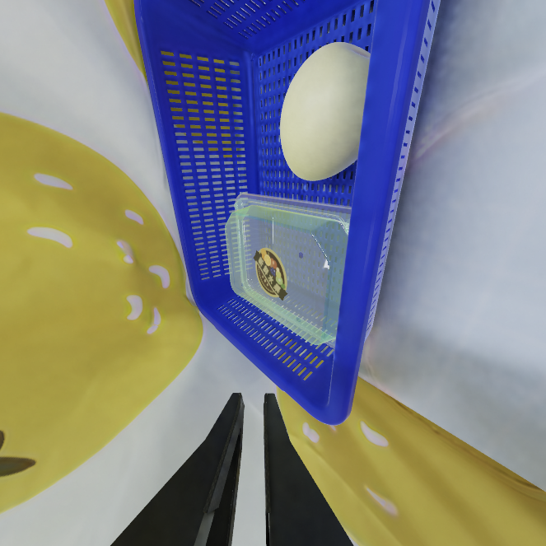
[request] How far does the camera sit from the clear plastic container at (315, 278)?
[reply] approximately 0.191 metres
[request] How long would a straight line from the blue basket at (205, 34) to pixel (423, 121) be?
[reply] approximately 0.229 metres
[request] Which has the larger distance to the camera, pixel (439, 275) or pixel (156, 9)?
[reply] pixel (156, 9)
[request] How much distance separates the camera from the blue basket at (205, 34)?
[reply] approximately 0.252 metres
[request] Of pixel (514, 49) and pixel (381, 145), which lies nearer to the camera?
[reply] pixel (381, 145)
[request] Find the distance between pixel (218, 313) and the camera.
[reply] approximately 0.322 metres
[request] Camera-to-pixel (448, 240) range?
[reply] approximately 0.184 metres
